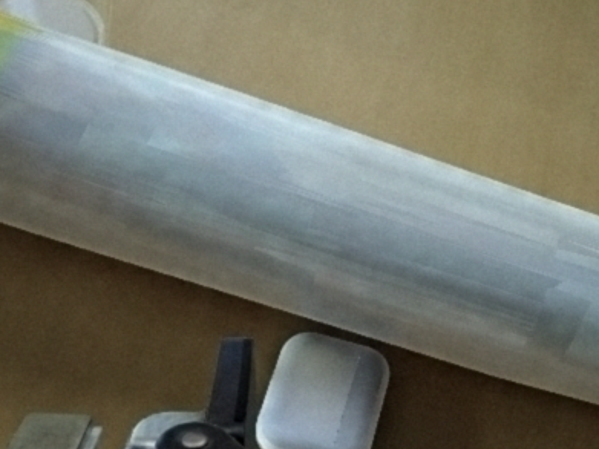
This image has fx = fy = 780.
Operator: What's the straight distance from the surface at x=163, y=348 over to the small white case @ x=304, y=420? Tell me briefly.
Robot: approx 6.7 cm
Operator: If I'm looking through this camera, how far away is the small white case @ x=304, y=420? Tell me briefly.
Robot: It's about 28.5 cm away.
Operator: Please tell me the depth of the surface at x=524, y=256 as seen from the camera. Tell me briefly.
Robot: 28.0 cm or so.
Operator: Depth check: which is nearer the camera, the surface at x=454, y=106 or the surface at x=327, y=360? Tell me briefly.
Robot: That's the surface at x=327, y=360.
